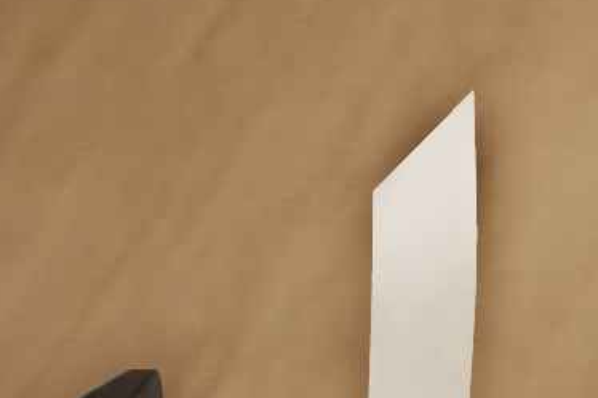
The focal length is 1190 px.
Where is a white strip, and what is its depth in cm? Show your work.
Location: (429, 365)
Endpoints: (372, 265), (476, 267)
Apparent size = sqrt((476 - 372)**2 + (267 - 265)**2) = 104 px
Real size ~ 1.2 cm
Distance from the camera = focal length * real size / apparent size = 1190 * 1.2 / 104 = 13.7 cm
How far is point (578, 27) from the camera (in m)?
0.142
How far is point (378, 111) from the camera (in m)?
0.141
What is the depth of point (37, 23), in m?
0.142
